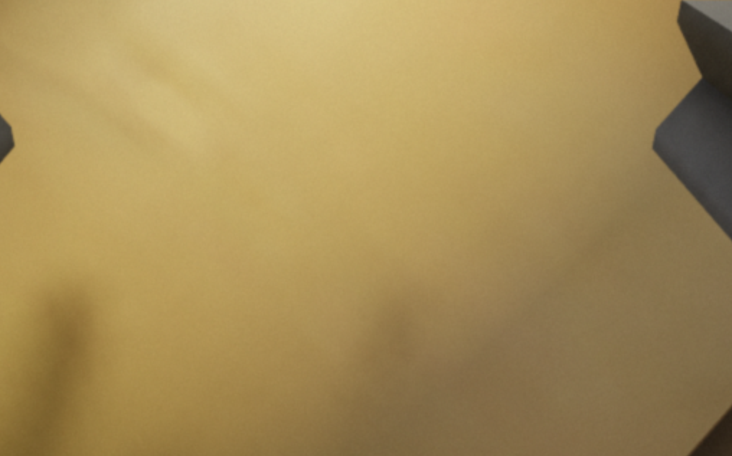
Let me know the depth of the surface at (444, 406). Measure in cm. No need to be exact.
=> roughly 28cm
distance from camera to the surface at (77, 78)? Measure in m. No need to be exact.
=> roughly 0.25m
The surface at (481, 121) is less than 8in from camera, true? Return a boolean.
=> false
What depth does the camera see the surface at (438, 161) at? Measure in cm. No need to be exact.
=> roughly 27cm
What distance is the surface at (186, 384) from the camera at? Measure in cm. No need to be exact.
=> roughly 27cm
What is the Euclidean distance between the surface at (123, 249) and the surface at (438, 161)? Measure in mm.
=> roughly 104mm
